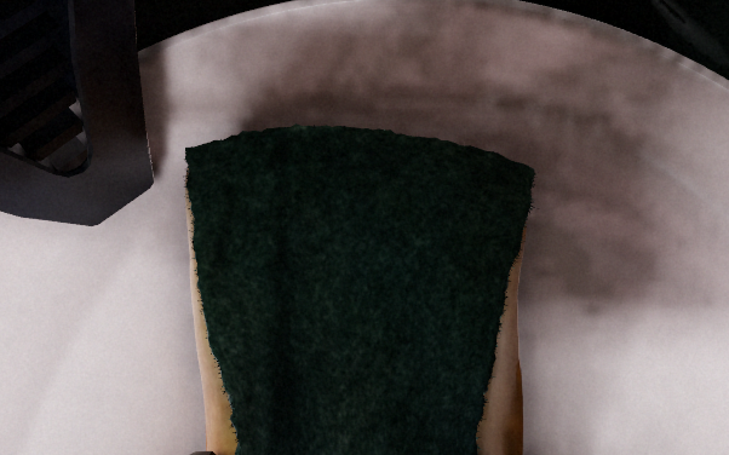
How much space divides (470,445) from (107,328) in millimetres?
66

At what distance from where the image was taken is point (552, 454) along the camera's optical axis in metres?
0.11

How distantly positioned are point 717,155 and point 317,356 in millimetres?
85

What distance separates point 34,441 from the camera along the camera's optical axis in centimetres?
10.5

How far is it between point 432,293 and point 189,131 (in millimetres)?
60

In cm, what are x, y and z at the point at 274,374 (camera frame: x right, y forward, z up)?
(-1.2, 8.4, -2.0)

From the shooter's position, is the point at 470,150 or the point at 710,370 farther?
the point at 710,370

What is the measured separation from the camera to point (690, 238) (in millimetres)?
119

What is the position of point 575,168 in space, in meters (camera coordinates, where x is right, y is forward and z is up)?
(0.042, 0.123, 0.012)

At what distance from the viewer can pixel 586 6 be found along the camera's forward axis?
5.10 inches

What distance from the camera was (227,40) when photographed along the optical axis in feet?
0.36

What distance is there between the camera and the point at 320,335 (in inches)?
3.31

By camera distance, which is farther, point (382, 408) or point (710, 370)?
point (710, 370)

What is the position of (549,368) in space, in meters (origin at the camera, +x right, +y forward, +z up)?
(0.033, 0.111, -0.025)

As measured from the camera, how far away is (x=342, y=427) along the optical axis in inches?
3.29

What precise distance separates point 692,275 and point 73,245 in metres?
0.12

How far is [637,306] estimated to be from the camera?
4.53 inches

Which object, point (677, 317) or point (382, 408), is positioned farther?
point (677, 317)

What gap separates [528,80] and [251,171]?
0.06 meters

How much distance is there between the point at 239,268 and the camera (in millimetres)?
84
